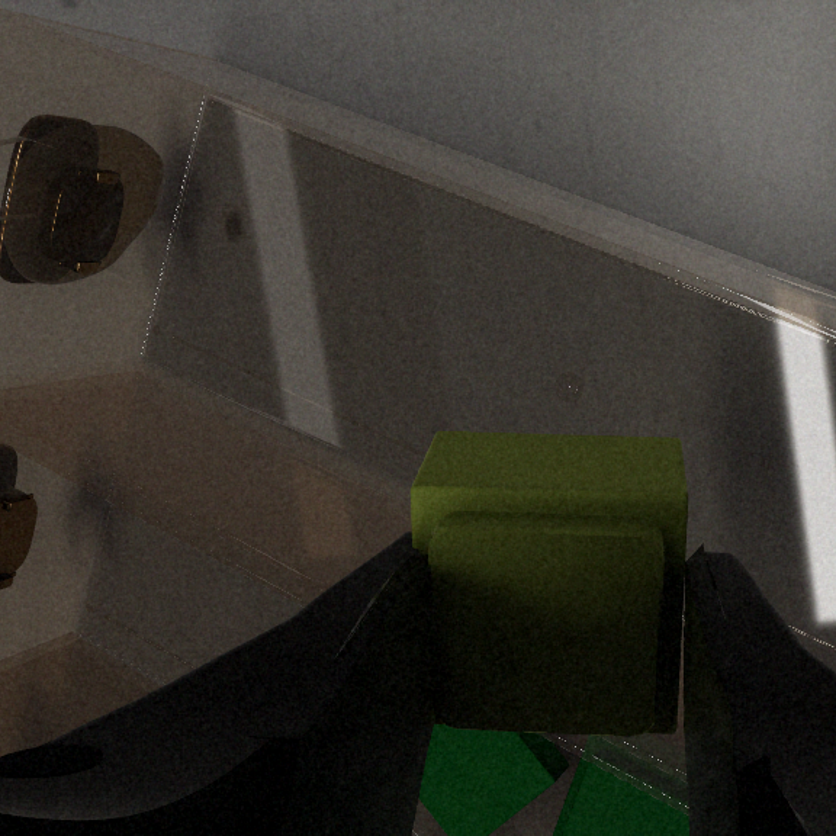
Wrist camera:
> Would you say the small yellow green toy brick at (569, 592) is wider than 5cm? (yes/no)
no
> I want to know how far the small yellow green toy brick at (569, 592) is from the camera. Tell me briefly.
It's 13.2cm away.
